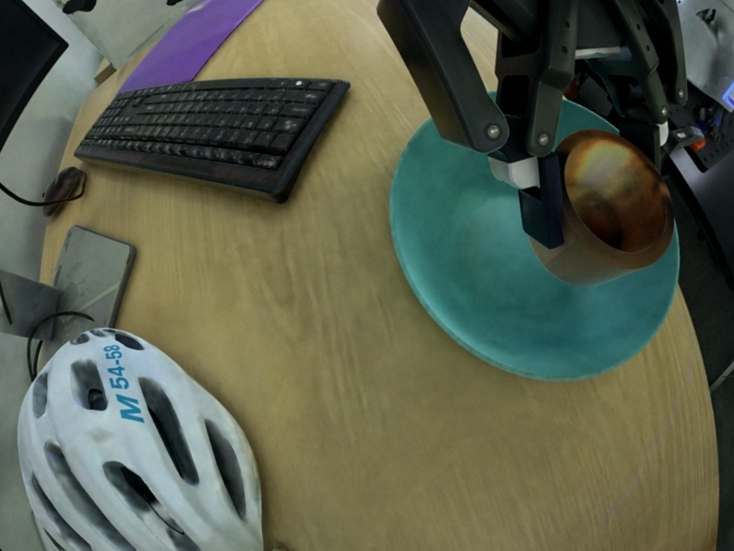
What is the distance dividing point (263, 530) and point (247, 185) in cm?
27.0

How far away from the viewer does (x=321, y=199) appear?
241 mm

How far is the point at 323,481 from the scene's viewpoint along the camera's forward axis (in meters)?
0.186

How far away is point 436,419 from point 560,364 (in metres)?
0.085

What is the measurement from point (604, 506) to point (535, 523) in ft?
0.187

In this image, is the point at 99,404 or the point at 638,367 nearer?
the point at 99,404

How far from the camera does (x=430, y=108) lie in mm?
96

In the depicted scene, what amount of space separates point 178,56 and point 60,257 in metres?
0.359

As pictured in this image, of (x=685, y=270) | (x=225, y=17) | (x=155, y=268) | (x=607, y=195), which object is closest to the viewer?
(x=607, y=195)

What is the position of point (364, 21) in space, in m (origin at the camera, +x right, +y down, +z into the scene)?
(-0.003, -0.311, 0.302)

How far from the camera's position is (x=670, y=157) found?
0.238 m

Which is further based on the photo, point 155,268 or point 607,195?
point 155,268

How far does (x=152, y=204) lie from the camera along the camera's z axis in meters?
0.281

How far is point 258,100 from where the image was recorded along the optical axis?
262 millimetres

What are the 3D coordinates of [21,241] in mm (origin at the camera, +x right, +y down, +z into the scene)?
(-554, -51, 290)

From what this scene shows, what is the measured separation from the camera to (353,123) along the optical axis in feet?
0.841

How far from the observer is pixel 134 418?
129mm
